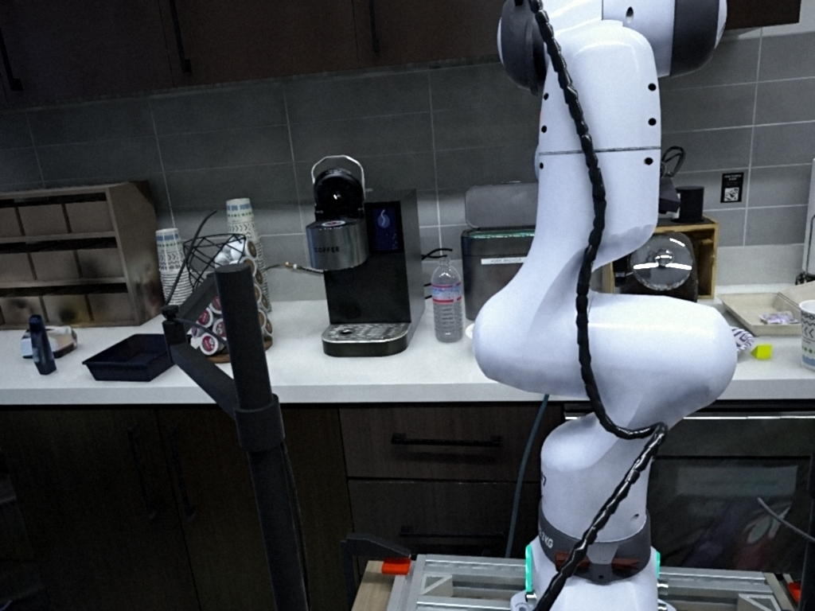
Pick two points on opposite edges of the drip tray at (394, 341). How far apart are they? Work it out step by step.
Actual span ~ 20.5 cm
Edges: (321, 341), (411, 339)
Apparent span = sqrt((411 - 321)**2 + (341 - 339)**2) = 90 px
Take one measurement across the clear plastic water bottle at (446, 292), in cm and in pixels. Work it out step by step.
Actual span ~ 18.1 cm
Edges: (445, 264), (449, 342)
Apparent span = sqrt((449 - 445)**2 + (342 - 264)**2) = 78 px
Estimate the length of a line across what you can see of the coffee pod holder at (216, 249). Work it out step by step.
Actual span ~ 14.8 cm
Edges: (187, 269), (242, 234)
Apparent span = sqrt((242 - 187)**2 + (269 - 234)**2) = 65 px
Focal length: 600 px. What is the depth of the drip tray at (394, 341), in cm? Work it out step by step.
Depth = focal length * actual span / apparent span = 600 * 20.5 / 90 = 136.7 cm
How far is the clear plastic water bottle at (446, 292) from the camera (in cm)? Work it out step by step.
Depth = focal length * actual span / apparent span = 600 * 18.1 / 78 = 139.2 cm
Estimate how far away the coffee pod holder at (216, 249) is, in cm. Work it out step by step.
Depth = focal length * actual span / apparent span = 600 * 14.8 / 65 = 136.6 cm
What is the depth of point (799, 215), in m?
1.55
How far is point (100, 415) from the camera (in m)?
1.34
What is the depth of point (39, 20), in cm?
138.0
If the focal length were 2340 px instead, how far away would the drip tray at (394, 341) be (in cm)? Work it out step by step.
Depth = focal length * actual span / apparent span = 2340 * 20.5 / 90 = 533.0 cm
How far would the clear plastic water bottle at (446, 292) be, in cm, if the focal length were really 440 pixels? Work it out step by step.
Depth = focal length * actual span / apparent span = 440 * 18.1 / 78 = 102.1 cm
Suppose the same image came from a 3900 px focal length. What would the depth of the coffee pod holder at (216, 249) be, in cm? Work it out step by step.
Depth = focal length * actual span / apparent span = 3900 * 14.8 / 65 = 888.0 cm
